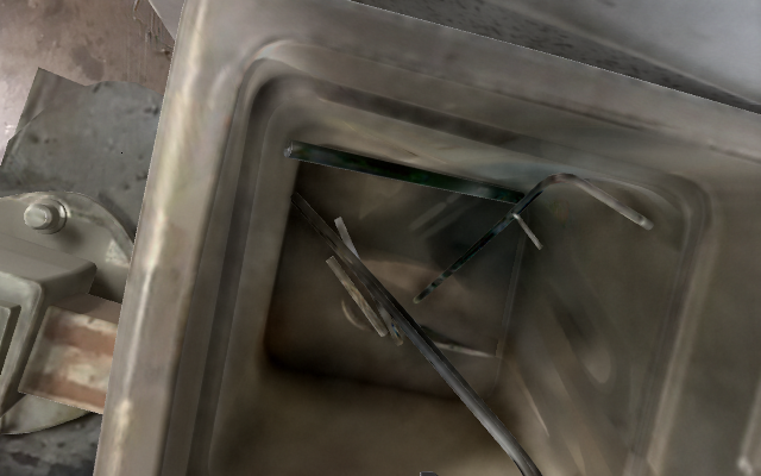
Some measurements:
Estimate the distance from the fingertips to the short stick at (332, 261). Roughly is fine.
19 cm.
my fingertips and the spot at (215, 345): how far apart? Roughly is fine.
8 cm.
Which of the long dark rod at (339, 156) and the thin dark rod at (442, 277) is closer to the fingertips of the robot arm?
The long dark rod.
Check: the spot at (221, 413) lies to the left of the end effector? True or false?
True.
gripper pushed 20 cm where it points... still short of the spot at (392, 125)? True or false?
False.
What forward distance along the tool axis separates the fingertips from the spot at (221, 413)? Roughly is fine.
7 cm.
